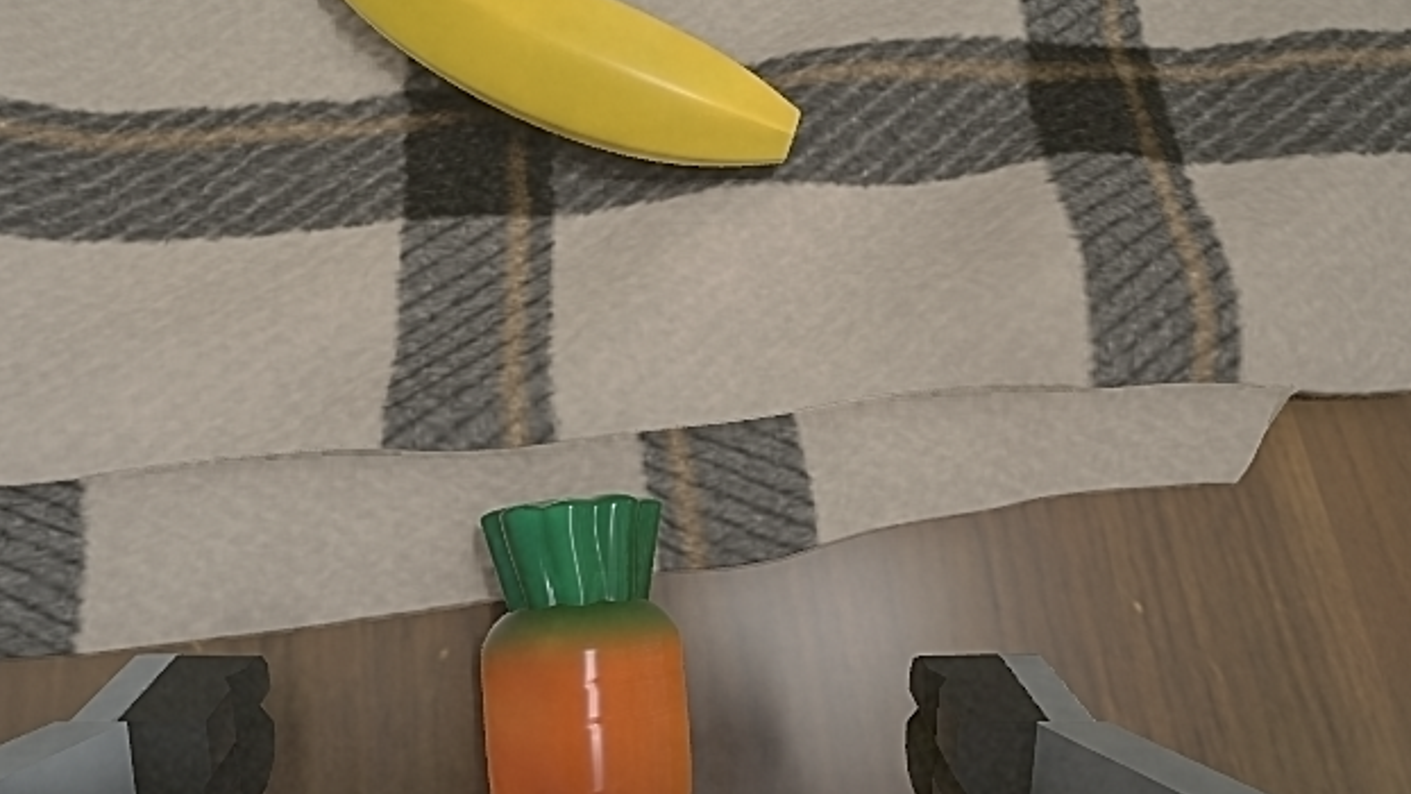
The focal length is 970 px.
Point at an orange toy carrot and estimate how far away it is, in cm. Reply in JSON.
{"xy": [572, 586], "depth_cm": 17.7}
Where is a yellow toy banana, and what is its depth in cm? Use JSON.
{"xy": [654, 105], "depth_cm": 21.4}
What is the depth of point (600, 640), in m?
0.170
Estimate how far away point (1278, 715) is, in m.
0.205
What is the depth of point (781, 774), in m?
0.201
